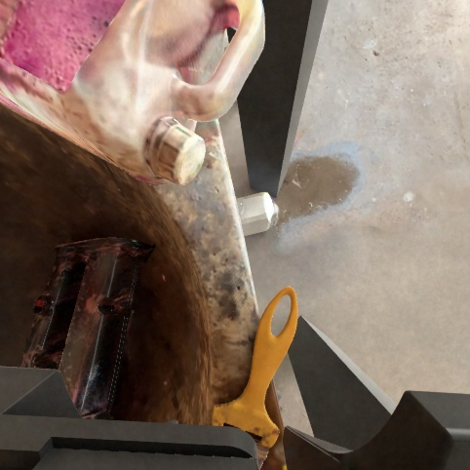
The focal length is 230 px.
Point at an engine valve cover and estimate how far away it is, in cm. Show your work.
Location: (101, 301)
Edges: (32, 309), (126, 333)
Size in the image = sqrt((126 - 32)**2 + (333 - 309)**2) = 97 px
True size ~ 17.4 cm
Depth = focal length * true size / size in the image = 230 * 17.4 / 97 = 41.3 cm
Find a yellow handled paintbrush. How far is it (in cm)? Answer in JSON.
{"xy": [246, 414], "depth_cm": 25.0}
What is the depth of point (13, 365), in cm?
49.7
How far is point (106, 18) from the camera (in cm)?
24.6
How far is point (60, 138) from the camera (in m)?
0.313
